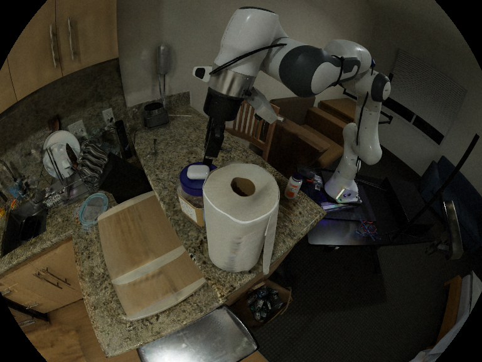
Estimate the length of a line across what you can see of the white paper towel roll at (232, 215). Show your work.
True size ≈ 13.2 cm
Edges: (204, 212), (276, 221)
Size in pixels = sqrt((276 - 204)^2 + (221 - 212)^2) = 73 px
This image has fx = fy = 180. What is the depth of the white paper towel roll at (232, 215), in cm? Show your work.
Depth = focal length * true size / size in pixels = 180 * 13.2 / 73 = 32.5 cm
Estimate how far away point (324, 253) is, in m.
1.495
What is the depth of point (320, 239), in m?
0.812
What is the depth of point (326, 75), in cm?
24.7
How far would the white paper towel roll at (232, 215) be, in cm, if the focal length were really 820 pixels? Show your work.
Depth = focal length * true size / size in pixels = 820 * 13.2 / 73 = 148.3 cm
